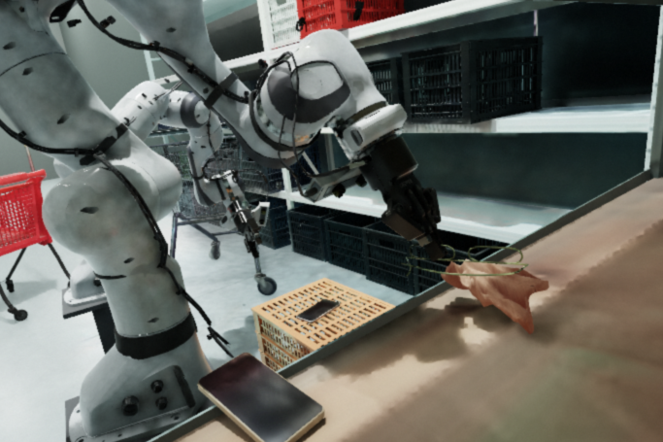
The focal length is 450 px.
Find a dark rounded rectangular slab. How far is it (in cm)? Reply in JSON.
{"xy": [246, 389], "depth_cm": 51.4}
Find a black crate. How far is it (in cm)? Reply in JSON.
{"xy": [521, 100], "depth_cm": 175.5}
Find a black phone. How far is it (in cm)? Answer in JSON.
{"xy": [322, 311], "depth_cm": 146.2}
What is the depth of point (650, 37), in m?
1.610
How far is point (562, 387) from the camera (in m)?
0.494
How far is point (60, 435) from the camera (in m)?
1.461
